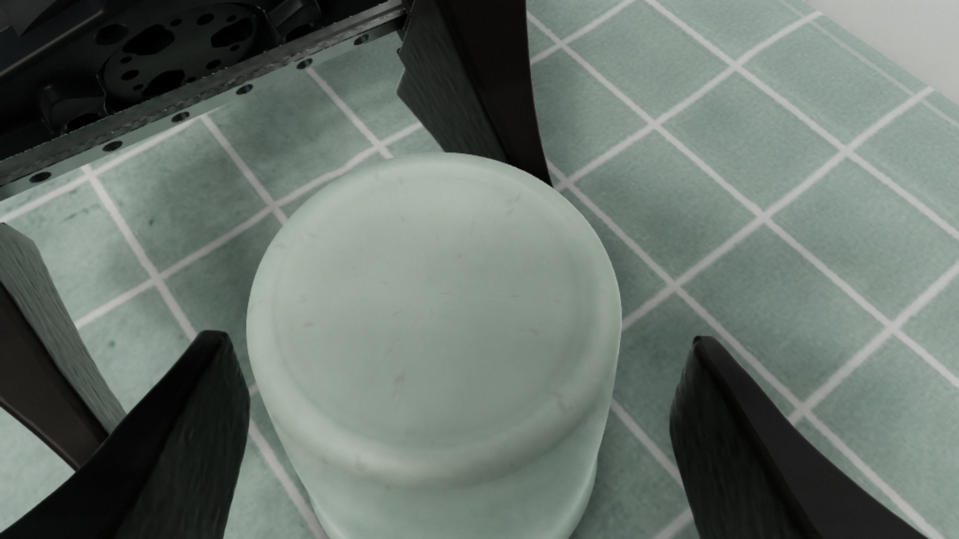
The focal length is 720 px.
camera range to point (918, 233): 9 in
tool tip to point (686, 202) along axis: 3 in
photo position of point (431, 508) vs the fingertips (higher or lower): lower
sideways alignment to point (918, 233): 5 in right
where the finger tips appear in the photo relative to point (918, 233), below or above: below
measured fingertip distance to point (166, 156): 6 in
